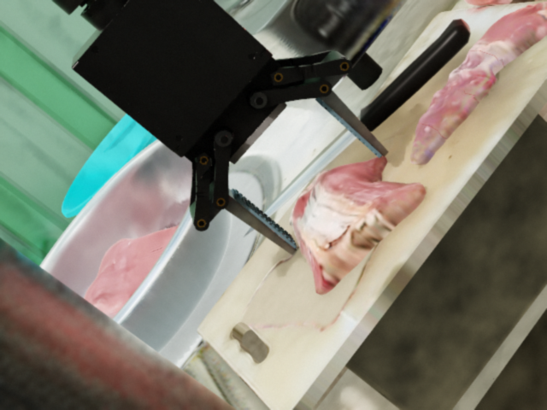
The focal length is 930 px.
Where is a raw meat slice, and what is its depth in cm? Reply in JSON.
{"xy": [431, 140], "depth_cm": 63.3}
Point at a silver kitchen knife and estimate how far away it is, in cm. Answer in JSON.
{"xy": [430, 67], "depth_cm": 70.1}
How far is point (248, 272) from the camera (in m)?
0.749
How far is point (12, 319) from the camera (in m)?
0.229
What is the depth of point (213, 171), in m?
0.665
